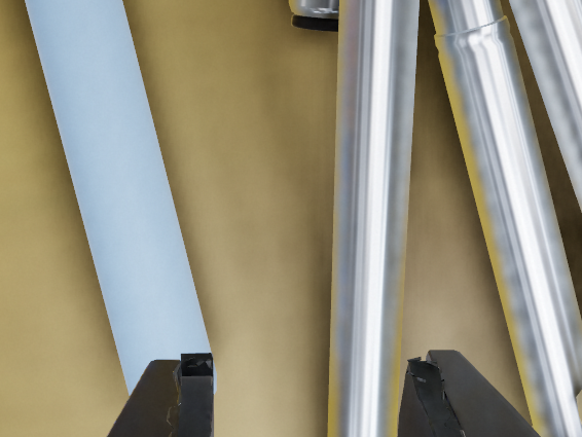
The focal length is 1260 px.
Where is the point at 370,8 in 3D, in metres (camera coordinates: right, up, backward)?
(0.009, 0.024, -0.147)

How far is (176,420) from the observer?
0.301 ft

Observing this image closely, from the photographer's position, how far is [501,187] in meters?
0.162

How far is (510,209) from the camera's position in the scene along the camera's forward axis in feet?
0.532

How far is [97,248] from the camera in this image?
17.1cm

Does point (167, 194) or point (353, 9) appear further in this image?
point (167, 194)

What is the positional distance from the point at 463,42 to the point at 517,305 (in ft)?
0.116

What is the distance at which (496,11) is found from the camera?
15.8cm

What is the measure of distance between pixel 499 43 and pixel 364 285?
3.5cm

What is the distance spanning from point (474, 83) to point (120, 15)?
48mm

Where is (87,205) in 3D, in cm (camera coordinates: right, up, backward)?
(-2.7, 0.2, -17.0)

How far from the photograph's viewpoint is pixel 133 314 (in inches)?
6.73

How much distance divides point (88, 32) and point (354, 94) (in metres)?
0.037

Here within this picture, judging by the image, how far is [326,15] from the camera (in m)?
0.165

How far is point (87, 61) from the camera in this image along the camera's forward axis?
16.5cm

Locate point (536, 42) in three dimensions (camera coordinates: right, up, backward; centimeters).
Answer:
(3.0, 2.1, -15.5)

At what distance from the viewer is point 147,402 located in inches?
3.75
